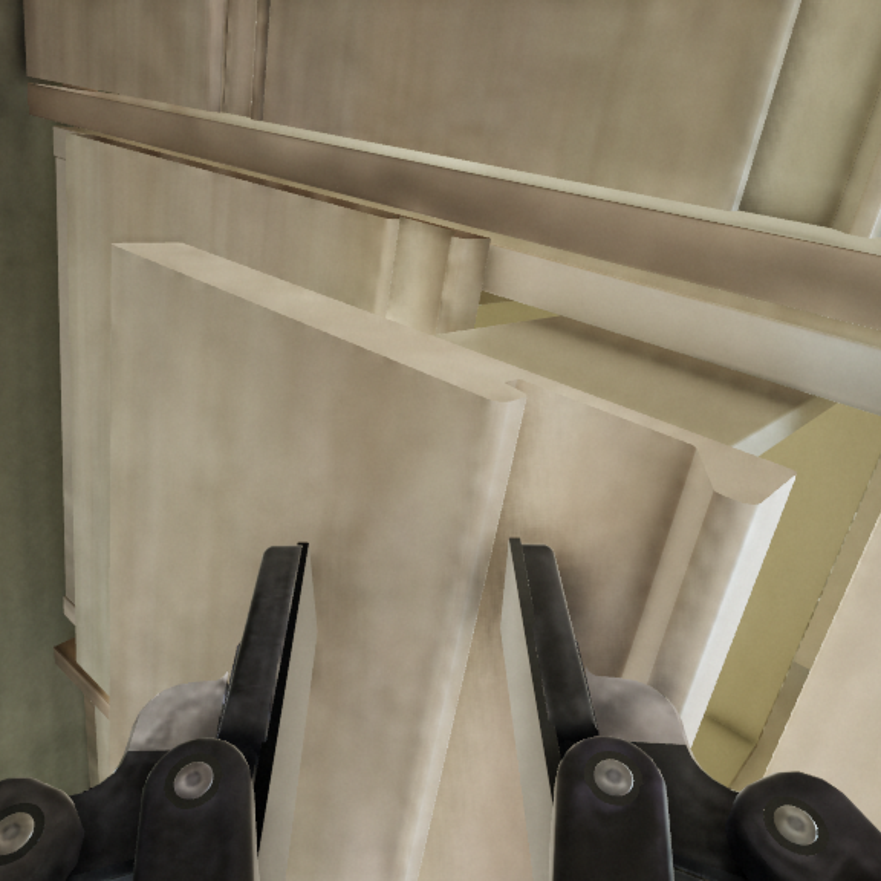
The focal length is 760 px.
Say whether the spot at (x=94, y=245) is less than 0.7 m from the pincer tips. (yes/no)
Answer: Yes
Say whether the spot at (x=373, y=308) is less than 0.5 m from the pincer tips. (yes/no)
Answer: Yes
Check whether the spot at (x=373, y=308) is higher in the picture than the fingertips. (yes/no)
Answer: Yes
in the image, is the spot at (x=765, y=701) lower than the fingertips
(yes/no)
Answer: Yes
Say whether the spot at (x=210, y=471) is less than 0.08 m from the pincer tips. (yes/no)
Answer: Yes
